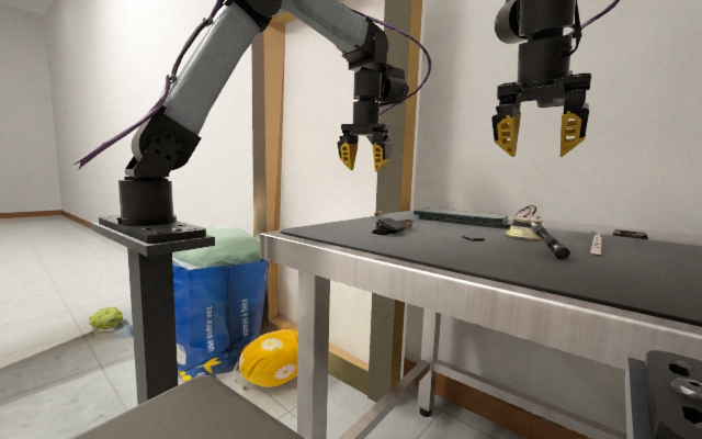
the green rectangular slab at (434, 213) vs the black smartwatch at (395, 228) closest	The black smartwatch
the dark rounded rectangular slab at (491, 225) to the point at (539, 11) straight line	13.5 inches
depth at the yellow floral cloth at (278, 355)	40.0 inches
